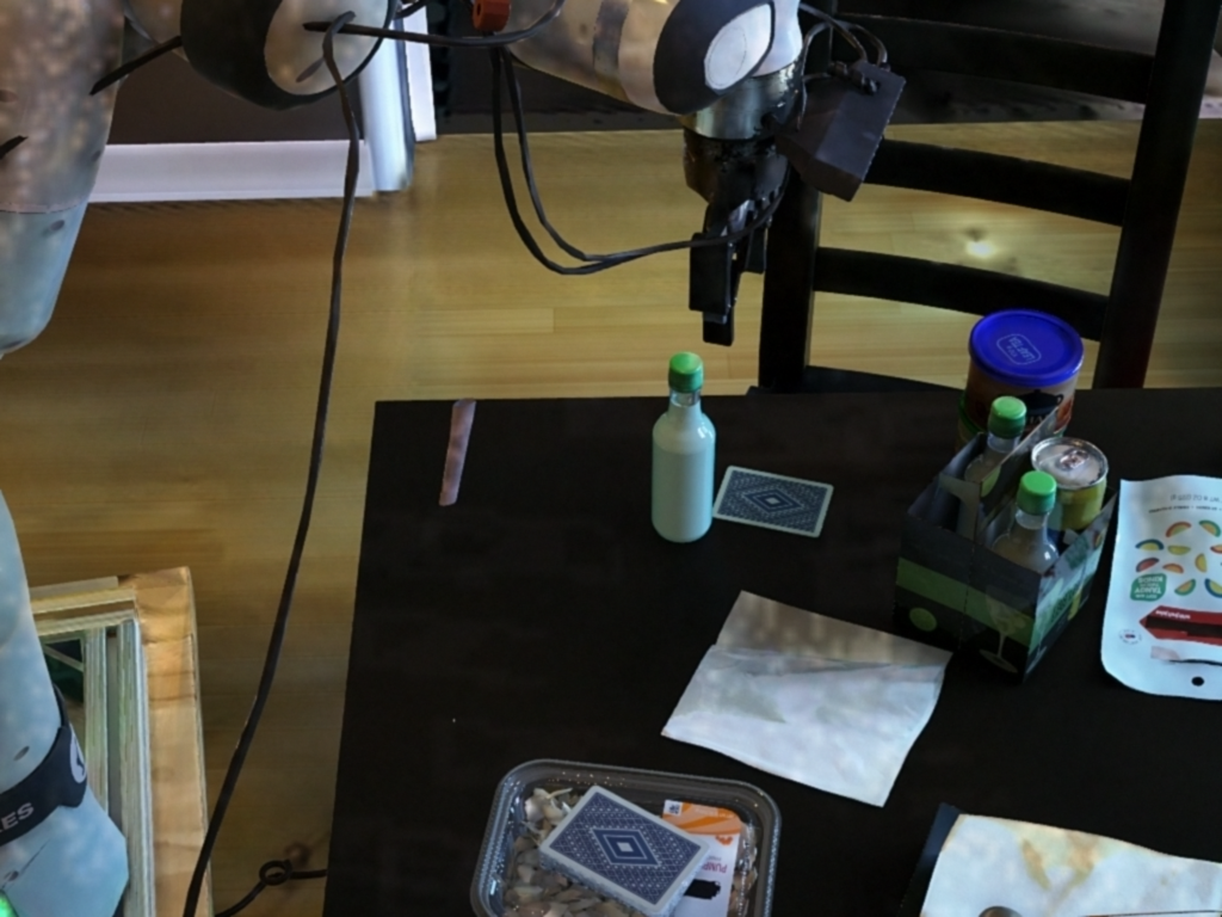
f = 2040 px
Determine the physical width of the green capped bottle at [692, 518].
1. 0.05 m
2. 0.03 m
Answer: 1.
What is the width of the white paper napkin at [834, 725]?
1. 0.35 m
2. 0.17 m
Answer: 2.
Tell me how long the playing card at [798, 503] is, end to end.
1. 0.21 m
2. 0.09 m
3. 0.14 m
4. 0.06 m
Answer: 2.
